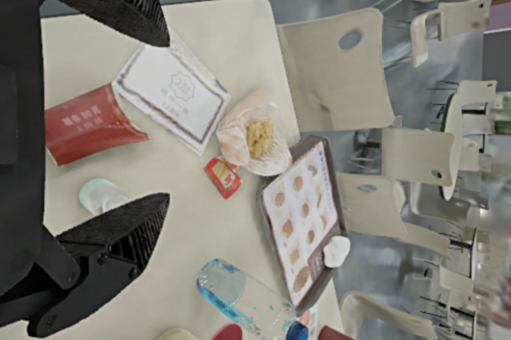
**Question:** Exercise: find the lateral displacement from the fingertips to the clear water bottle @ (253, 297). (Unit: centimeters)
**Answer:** right 1.5 cm

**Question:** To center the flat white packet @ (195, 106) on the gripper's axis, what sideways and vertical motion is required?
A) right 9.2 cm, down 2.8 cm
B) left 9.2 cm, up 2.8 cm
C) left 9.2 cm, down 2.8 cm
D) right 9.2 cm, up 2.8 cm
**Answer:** B

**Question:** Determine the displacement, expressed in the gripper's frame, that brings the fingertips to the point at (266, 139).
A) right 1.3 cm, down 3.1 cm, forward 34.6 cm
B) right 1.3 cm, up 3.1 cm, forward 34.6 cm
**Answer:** A

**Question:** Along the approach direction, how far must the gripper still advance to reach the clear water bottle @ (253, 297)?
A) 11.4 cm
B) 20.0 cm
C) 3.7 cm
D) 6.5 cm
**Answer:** B

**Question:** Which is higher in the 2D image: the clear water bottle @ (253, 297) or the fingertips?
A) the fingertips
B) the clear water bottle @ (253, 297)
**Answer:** A

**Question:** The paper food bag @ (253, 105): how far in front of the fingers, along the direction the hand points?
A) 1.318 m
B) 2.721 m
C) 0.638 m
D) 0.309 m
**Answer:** D

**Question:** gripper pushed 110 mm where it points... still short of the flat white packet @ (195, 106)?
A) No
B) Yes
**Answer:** B

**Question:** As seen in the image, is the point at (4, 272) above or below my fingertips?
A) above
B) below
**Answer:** B

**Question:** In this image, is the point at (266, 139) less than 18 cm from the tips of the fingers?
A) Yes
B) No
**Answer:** B

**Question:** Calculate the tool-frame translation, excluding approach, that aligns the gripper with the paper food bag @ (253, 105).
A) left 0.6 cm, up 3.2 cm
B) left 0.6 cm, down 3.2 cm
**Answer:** A

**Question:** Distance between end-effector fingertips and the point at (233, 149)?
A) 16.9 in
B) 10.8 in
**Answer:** B

